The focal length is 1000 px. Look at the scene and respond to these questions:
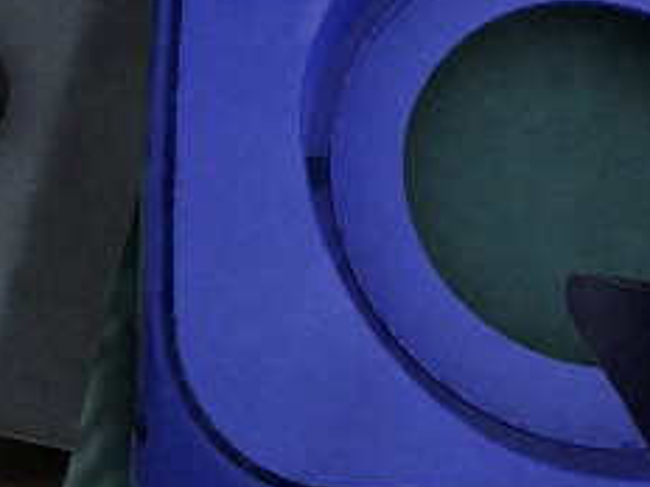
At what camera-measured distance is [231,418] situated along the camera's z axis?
7.66 inches

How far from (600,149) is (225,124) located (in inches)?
4.31

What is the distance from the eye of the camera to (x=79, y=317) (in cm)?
72.8

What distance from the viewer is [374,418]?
0.20 metres

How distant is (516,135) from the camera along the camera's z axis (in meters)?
0.26

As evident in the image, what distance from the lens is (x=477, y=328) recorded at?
0.744 ft

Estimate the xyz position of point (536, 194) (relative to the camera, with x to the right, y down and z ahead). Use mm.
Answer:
(53, -13, 256)

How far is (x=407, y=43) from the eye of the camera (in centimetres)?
24.2

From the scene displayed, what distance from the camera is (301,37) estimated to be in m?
0.21

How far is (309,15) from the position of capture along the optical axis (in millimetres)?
209

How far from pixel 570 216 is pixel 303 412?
9.7 centimetres

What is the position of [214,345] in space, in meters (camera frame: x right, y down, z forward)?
(-0.022, 0.020, 0.194)

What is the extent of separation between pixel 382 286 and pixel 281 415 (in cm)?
4.5

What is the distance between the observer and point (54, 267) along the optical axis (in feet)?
2.41

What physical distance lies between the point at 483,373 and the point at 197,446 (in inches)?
2.66

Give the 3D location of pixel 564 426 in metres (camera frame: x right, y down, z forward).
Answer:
(0.051, 0.039, 0.223)
